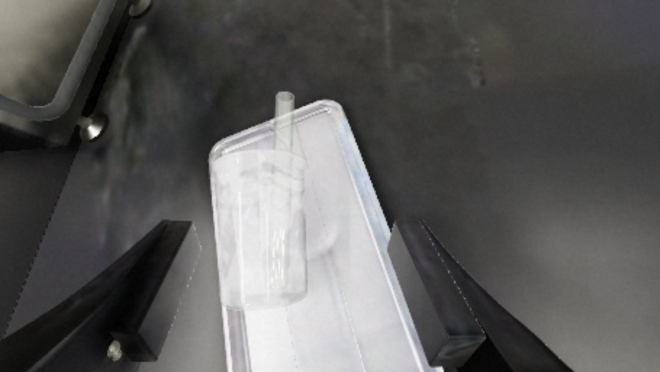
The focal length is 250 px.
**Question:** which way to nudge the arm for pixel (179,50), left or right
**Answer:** Left!

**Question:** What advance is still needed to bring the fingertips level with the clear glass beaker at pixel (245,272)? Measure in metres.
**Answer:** Roughly 0.019 metres ahead of the tips.

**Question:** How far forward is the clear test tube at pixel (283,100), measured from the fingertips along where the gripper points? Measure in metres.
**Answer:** 0.160 metres from the fingertips.

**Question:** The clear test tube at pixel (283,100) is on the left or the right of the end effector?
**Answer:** Confirmed: left.

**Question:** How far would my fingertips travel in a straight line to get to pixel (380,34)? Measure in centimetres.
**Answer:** It measures 25.7 centimetres.

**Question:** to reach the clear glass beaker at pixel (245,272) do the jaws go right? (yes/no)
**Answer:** no

